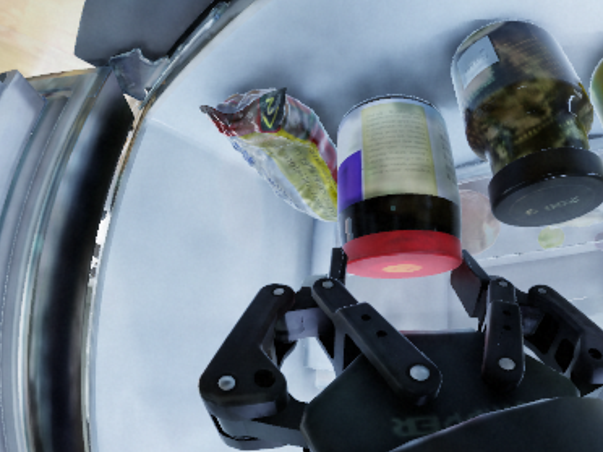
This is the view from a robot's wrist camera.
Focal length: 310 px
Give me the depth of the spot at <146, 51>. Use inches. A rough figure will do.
About 8 inches
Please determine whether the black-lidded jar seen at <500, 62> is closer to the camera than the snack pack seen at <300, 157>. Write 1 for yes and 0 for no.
1
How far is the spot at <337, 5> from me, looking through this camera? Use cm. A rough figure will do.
About 12 centimeters
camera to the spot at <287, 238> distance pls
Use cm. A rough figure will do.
About 30 centimeters
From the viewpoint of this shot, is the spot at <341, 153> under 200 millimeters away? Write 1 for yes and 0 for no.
1
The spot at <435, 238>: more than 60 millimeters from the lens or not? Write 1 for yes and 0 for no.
1
